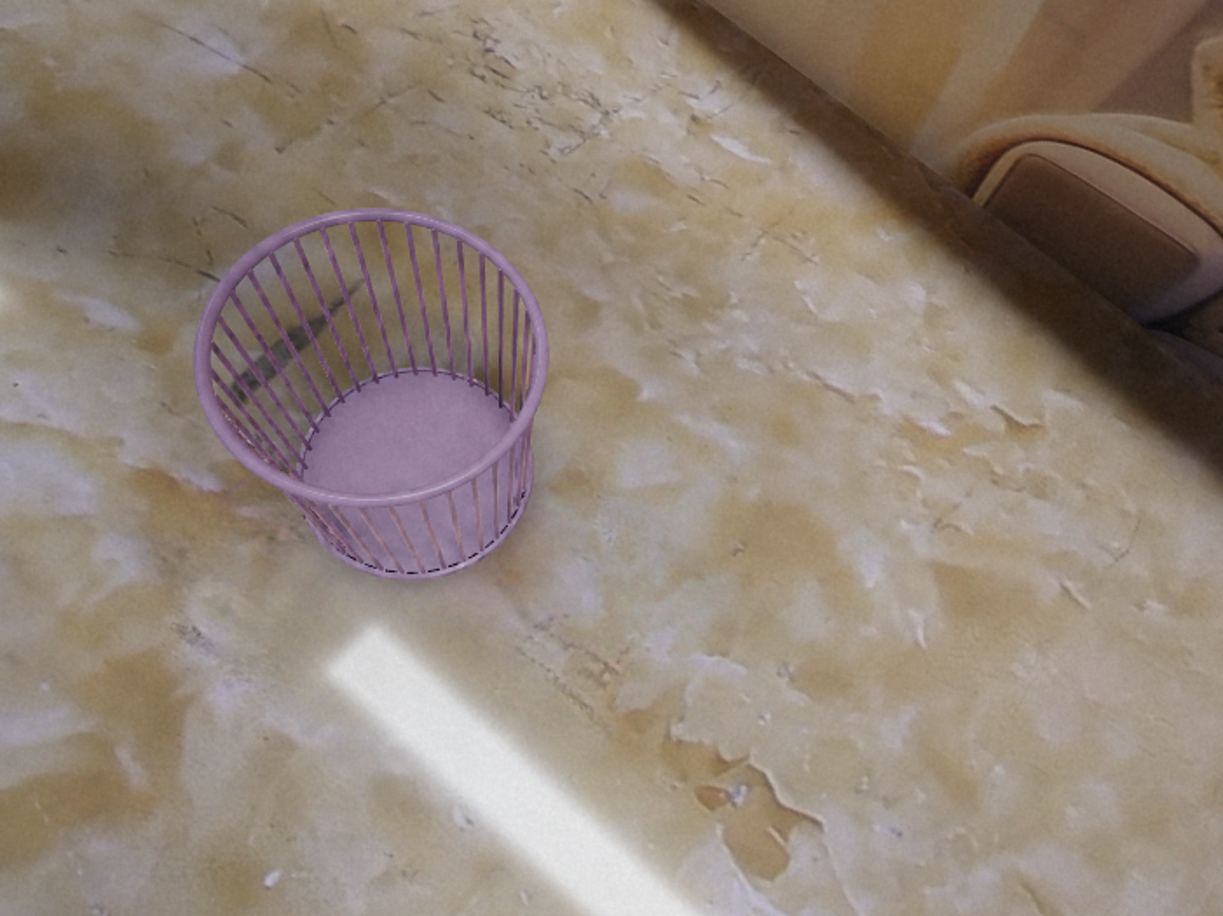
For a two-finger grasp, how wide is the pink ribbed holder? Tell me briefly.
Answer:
Approximately 7.7 cm.
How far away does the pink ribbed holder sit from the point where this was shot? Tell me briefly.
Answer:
Maybe 28.6 cm.
